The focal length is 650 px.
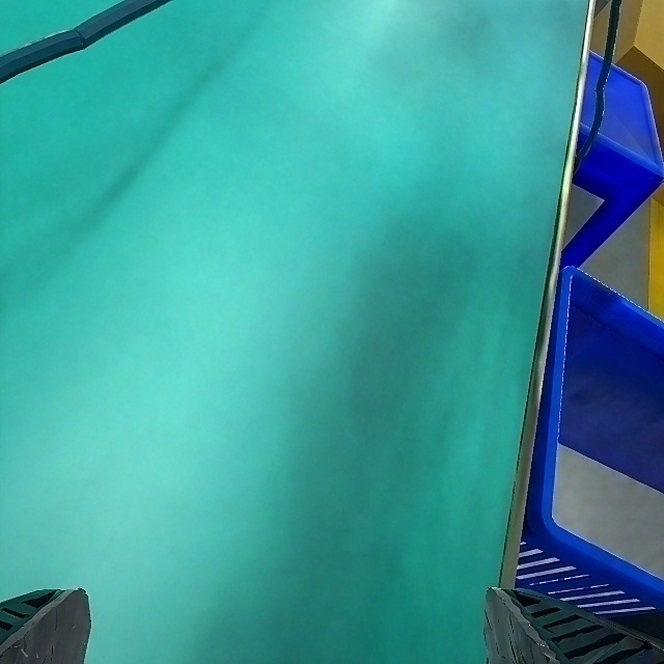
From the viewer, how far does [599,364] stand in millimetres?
1048

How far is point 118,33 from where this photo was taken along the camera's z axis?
1.093 ft

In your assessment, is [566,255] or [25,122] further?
[566,255]

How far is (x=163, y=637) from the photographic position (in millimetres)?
217

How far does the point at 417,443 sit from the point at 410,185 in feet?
0.526

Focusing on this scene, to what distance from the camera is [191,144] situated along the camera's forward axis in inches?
12.63

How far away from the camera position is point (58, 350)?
24.5 centimetres

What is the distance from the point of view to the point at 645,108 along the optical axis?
3.702 feet

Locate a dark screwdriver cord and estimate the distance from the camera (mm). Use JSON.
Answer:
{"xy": [30, 57], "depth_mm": 161}

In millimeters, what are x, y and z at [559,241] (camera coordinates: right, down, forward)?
(147, -59, 419)

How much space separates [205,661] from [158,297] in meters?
0.141

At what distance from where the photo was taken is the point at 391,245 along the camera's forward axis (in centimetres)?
35.1

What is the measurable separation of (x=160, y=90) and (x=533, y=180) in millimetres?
252

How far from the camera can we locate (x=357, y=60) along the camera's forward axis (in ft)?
1.358

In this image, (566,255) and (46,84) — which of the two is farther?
(566,255)

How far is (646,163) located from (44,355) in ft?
3.414

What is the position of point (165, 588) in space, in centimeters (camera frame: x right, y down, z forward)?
(-5.8, 8.9, 22.4)

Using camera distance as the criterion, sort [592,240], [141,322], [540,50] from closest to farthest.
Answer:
[141,322], [540,50], [592,240]
